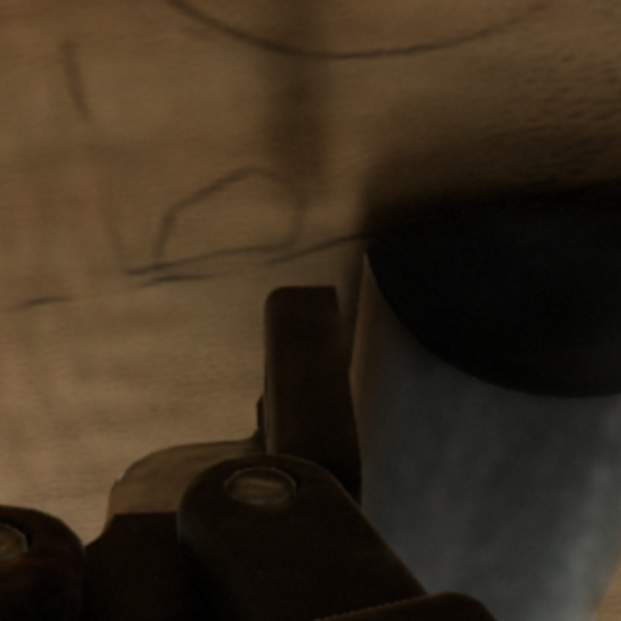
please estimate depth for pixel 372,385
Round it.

7 inches.

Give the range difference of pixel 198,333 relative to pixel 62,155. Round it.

1 inch.

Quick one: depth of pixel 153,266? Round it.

7 inches.

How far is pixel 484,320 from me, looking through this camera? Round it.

6 inches.

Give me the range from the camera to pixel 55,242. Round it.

7 inches.

